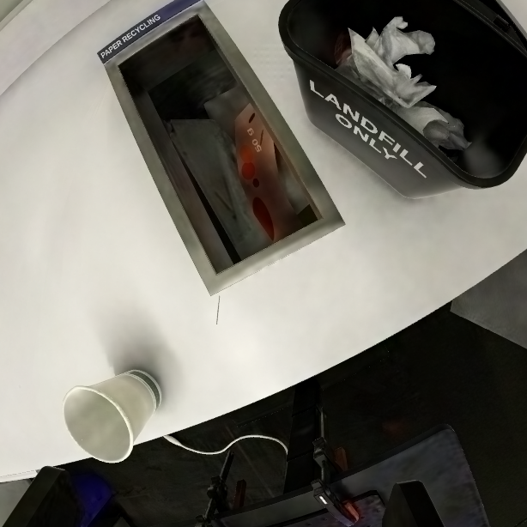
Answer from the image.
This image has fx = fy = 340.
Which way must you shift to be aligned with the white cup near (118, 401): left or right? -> left
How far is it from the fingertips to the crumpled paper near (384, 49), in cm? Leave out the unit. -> 29.8
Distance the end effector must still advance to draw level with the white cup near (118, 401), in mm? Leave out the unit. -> 195
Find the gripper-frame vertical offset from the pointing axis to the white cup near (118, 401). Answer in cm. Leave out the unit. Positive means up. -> -11.4
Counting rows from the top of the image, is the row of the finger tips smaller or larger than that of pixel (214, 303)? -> Larger.
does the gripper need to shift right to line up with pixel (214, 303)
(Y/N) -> N.
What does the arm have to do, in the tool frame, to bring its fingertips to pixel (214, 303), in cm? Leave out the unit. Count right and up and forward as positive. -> (-4.4, -3.9, 28.8)
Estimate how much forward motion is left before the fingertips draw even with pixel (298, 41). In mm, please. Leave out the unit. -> 188
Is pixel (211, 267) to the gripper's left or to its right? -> left
